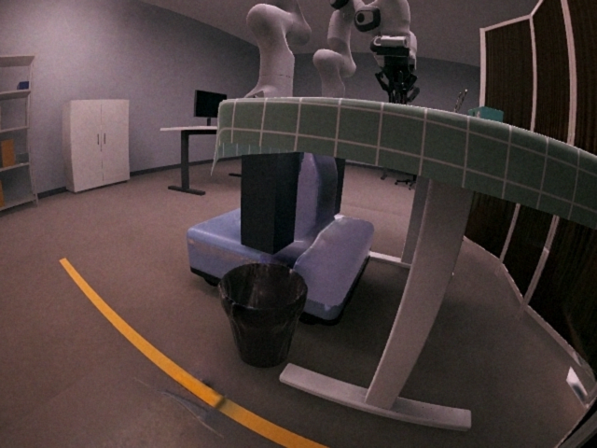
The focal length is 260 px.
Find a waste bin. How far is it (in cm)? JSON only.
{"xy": [276, 298], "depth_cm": 87.0}
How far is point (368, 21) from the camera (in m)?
0.58
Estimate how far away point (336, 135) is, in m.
0.28
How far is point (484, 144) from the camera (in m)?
0.21
